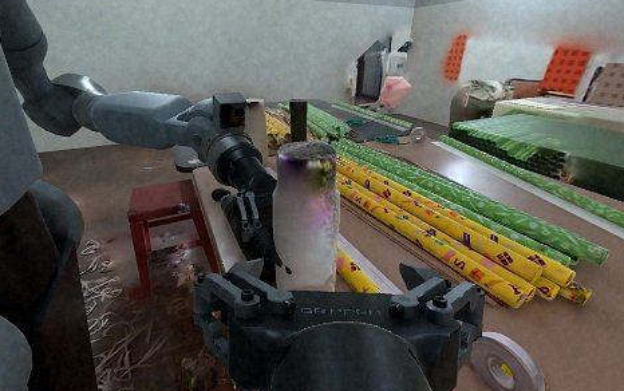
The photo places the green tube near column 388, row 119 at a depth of 142.5 cm.
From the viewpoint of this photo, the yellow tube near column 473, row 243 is 49.9 cm away.
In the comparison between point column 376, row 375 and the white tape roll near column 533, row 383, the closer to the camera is point column 376, row 375.
